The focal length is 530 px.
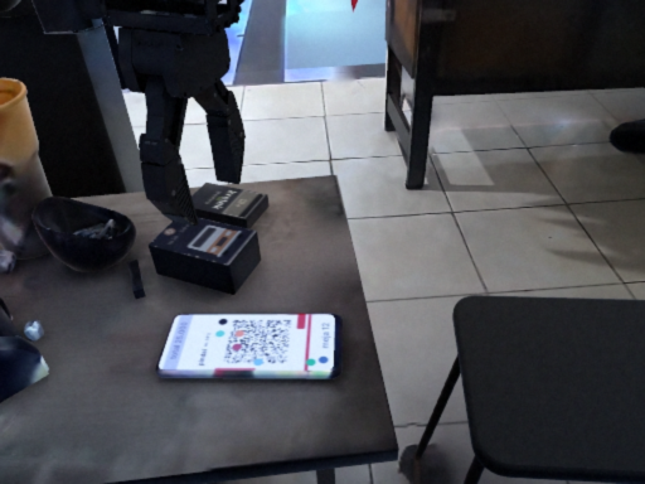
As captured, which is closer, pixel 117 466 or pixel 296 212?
pixel 117 466

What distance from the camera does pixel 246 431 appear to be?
0.41m

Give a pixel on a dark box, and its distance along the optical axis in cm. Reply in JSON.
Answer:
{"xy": [193, 271], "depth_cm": 52.9}

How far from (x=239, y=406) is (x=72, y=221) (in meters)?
0.31

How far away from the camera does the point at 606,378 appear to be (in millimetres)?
728

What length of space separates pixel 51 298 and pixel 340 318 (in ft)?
0.97

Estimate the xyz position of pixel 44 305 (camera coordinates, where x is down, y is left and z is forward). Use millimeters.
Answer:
(63, 276, 528)

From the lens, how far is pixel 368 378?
1.454ft

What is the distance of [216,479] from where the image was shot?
39.2 centimetres

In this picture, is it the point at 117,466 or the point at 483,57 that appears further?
the point at 483,57

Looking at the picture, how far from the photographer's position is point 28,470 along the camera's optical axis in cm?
39.1

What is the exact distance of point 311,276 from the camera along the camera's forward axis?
0.55m

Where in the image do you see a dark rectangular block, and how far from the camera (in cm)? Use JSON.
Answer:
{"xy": [135, 276], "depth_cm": 54.0}

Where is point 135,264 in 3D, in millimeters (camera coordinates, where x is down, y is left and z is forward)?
(23, 196, 556)

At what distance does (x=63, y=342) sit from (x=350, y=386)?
26.8 centimetres

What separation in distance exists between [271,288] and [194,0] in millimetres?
268

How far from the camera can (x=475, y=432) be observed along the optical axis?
0.67 m

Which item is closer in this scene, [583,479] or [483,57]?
[583,479]

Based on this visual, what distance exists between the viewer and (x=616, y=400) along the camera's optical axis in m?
0.70

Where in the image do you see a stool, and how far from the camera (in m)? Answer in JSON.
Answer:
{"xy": [517, 368], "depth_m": 0.747}

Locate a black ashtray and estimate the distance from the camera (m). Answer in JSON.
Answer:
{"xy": [58, 221], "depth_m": 0.577}
